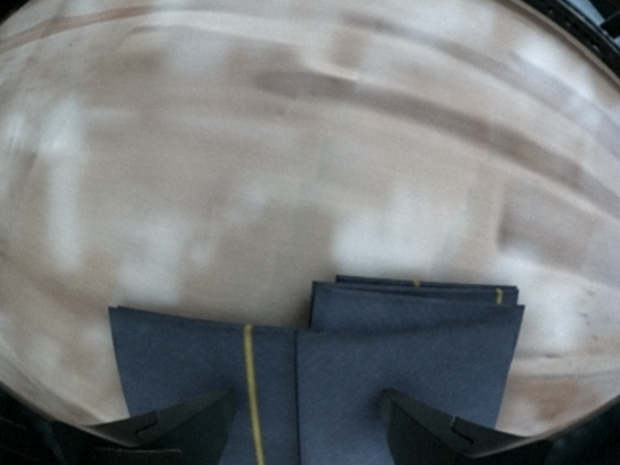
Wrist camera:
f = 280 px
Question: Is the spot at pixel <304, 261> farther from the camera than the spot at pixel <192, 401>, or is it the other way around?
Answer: The spot at pixel <304, 261> is farther.

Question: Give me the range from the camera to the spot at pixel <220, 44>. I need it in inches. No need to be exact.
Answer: Roughly 4 inches.

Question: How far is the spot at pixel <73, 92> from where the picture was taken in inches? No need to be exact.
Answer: Around 4 inches.

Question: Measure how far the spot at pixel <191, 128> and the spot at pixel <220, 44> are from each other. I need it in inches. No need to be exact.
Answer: They're about 2 inches apart.

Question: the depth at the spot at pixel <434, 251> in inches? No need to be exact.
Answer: I'd estimate 4 inches.

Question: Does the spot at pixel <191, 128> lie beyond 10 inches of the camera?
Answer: no

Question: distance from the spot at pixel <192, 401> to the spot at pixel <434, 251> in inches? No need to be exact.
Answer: Straight line: 4 inches.

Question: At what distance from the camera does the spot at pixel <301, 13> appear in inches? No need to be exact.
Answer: Somewhere near 4 inches.

